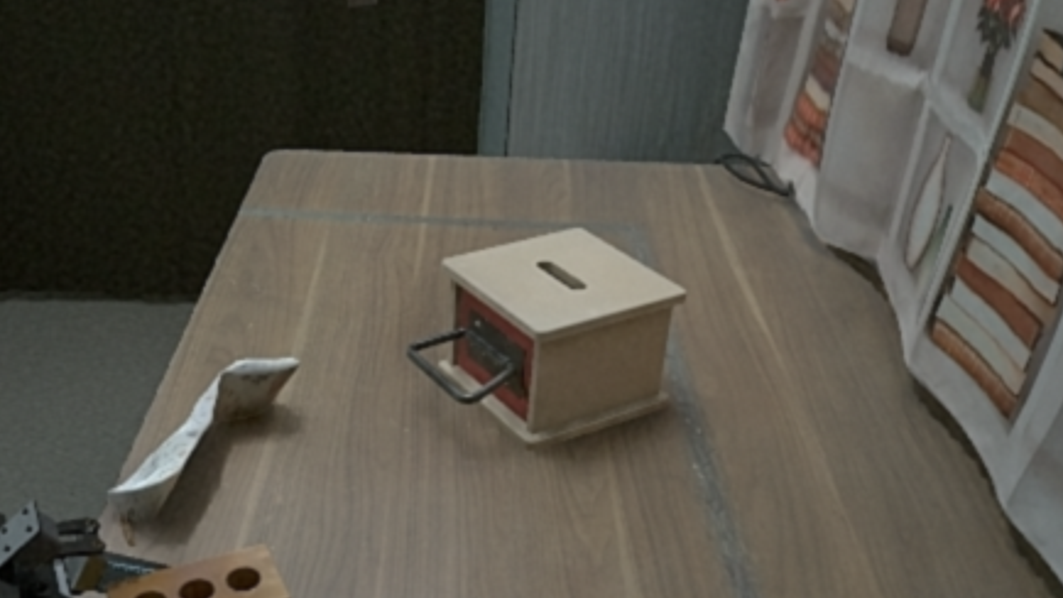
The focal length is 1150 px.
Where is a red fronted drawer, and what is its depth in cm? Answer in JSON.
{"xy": [503, 368], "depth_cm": 95.4}
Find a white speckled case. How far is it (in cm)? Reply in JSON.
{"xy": [150, 491], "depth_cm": 83.5}
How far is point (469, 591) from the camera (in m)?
0.805
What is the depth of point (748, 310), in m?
1.160
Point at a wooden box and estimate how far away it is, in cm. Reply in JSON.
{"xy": [628, 324], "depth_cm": 94.1}
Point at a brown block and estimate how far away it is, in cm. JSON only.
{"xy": [189, 596], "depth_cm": 69.6}
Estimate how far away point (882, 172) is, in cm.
116.1
